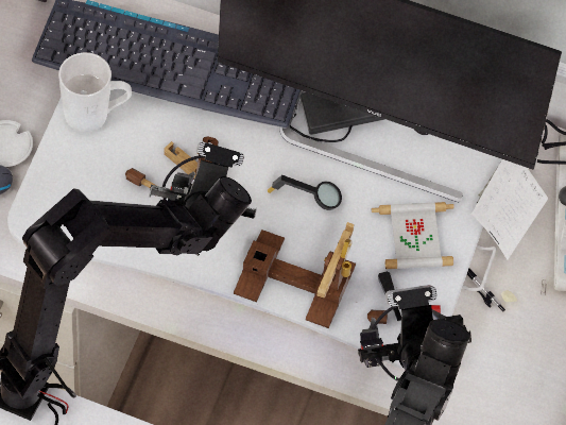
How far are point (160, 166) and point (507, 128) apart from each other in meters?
0.570

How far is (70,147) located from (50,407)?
46.2 cm

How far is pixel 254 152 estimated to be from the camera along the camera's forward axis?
14.776 ft

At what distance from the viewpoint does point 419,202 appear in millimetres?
4472

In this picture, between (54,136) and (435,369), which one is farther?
(54,136)

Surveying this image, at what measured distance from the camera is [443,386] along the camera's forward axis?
13.067 ft

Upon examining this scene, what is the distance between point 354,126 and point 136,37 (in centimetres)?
39.2

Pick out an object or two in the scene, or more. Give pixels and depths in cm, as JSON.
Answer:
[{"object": "cloth scroll", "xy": [419, 253], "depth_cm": 441.3}, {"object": "black monitor", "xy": [364, 57], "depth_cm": 433.3}, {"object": "trestle", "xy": [321, 306], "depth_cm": 435.3}, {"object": "white cup", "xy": [71, 84], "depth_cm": 447.3}, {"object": "white paper", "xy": [493, 209], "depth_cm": 444.8}]

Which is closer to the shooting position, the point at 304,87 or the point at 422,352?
the point at 422,352

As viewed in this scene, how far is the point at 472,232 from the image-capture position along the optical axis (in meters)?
4.449

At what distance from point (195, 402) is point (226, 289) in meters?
0.834

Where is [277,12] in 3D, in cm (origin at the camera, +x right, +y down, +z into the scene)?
(-0.8, -31.3, 431.8)

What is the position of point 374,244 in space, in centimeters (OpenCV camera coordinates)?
(14.7, 5.2, 442.8)

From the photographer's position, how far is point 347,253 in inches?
169.25

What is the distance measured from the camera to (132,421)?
14.136 feet

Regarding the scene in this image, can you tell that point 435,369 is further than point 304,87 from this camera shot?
No

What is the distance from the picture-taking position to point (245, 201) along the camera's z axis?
13.865 feet

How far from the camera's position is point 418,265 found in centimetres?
439.9
